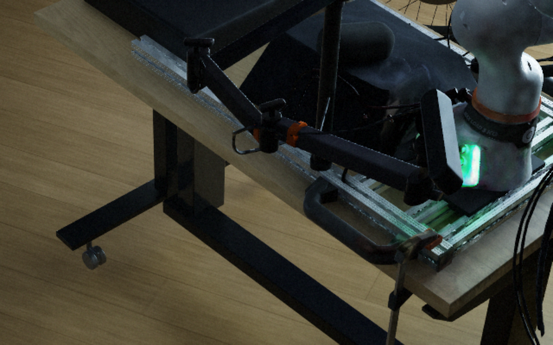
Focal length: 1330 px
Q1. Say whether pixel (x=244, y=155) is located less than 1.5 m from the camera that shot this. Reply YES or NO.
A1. NO

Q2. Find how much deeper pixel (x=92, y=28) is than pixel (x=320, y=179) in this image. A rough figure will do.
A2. about 0.4 m

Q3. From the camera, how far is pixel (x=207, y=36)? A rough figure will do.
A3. about 2.7 m

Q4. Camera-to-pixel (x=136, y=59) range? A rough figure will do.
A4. about 2.7 m

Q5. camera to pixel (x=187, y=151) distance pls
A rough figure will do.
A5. about 3.2 m

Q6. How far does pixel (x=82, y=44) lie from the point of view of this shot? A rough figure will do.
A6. about 2.8 m

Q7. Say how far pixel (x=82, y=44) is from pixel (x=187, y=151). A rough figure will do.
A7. about 0.5 m

